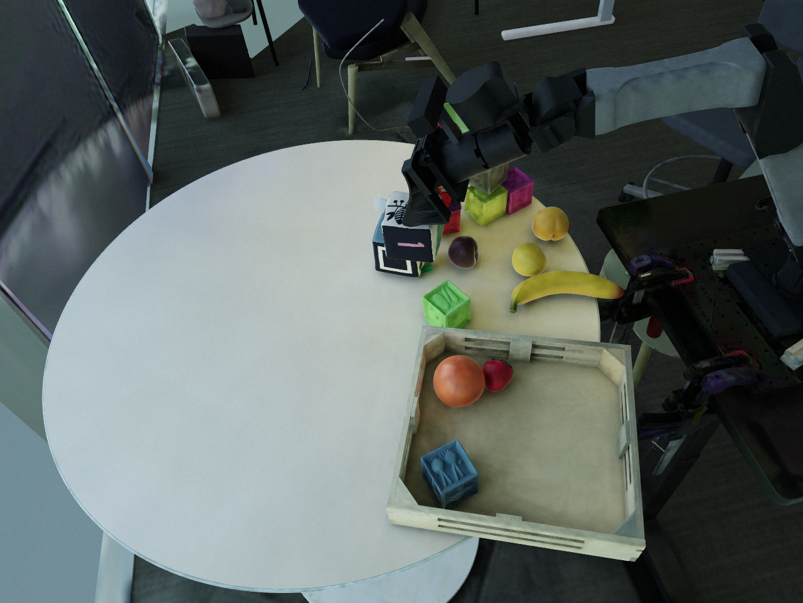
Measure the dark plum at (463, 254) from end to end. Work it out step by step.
Actual size ≈ 5.5 cm
Opposite edges: (463, 235), (463, 268)
Apparent size = 268 − 235 = 33 px
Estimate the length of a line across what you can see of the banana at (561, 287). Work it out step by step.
Actual size ≈ 16.1 cm
Opposite edges: (511, 295), (610, 280)
Apparent size = √((610 − 511)² + (295 − 280)²) = 100 px
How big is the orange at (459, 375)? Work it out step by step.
Actual size ≈ 7.1 cm
Opposite edges: (459, 355), (459, 406)
Apparent size = 406 − 355 = 51 px
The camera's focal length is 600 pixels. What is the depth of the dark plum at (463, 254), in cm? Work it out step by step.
Distance = focal length × actual size / apparent size = 600 × 5.5 / 33 = 100.0 cm
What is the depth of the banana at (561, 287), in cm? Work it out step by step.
Distance = focal length × actual size / apparent size = 600 × 16.1 / 100 = 96.6 cm
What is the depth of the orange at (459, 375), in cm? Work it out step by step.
Distance = focal length × actual size / apparent size = 600 × 7.1 / 51 = 83.5 cm
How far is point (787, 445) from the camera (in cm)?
84.1
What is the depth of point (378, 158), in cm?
126.8
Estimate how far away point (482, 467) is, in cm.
81.0
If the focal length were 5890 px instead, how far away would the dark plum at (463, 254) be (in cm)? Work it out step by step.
Distance = focal length × actual size / apparent size = 5890 × 5.5 / 33 = 981.7 cm
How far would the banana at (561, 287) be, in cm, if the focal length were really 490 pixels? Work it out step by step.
Distance = focal length × actual size / apparent size = 490 × 16.1 / 100 = 78.9 cm
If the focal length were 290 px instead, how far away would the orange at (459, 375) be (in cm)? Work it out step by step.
Distance = focal length × actual size / apparent size = 290 × 7.1 / 51 = 40.4 cm
